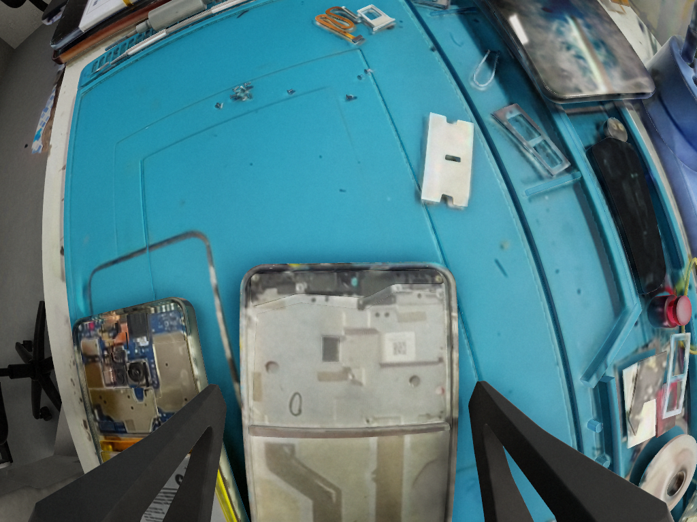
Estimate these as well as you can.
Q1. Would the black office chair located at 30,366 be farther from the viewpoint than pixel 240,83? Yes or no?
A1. Yes

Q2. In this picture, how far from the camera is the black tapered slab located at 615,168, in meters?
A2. Maybe 0.113 m.

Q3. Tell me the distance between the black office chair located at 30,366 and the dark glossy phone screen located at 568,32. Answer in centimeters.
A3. Approximately 155.7 cm.

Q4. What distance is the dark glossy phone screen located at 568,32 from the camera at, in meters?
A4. 0.115 m.

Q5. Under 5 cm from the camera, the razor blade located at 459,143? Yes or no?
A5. No

